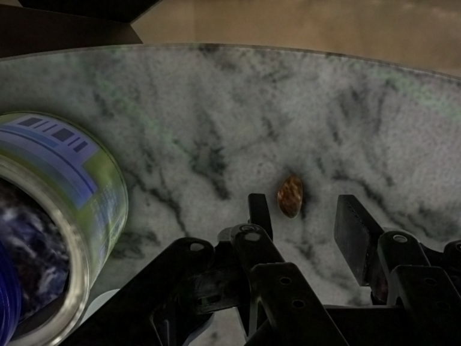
Looking at this frame, should the TCP go left to align with the spot at pixel <113, 180>?
A. Yes B. No

A.

How far should I advance the hand so its fingertips are level with the spot at pixel <104, 109>?
A. 0.09 meters B. 0.04 meters C. 0.02 meters

C.

Moving forward 0.01 meters along where it's aimed, does the hand stay short of the spot at pixel <157, 122>?
A. Yes B. No

A.

Lateral shift needed to align the end effector with the spot at pixel <104, 109>?
A. left: 0.09 meters B. right: 0.09 meters

A.

Please tell me if, in the camera image, the end effector must shift up or down to be aimed at the spot at pixel <113, 180>.
A. up B. down

A.

how far to strafe and how far to raise or lower to aim at the spot at pixel <157, 122>
A. right: 0.06 meters and down: 0.04 meters B. right: 0.06 meters and up: 0.04 meters C. left: 0.06 meters and up: 0.04 meters D. left: 0.06 meters and down: 0.04 meters

C.

